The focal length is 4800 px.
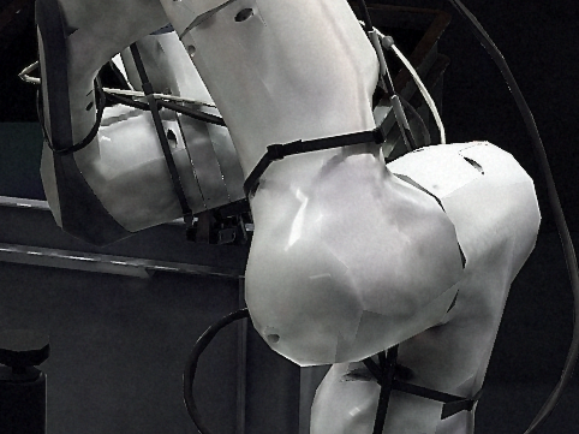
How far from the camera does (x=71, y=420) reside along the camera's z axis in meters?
4.03

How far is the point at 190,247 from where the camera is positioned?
3.94m

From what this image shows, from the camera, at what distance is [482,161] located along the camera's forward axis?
10.587 feet

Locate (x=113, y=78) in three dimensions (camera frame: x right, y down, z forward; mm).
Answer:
(-157, -123, 4287)

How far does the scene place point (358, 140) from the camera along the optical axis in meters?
3.14

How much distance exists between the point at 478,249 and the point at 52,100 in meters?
0.47

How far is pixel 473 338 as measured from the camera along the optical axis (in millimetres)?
3218

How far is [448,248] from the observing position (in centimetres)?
316.2

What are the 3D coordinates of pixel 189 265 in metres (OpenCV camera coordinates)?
(-0.082, 0.039, 3.945)

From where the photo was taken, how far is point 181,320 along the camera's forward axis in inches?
156.38

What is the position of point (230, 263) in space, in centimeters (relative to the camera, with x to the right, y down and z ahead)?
(-4.9, 3.8, 393.8)

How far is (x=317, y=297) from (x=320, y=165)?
0.10 m

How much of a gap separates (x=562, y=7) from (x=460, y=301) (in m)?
1.59

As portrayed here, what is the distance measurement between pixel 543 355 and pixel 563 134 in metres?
0.36

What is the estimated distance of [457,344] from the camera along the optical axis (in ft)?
10.55

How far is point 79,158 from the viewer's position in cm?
357.5

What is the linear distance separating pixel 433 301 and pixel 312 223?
103mm
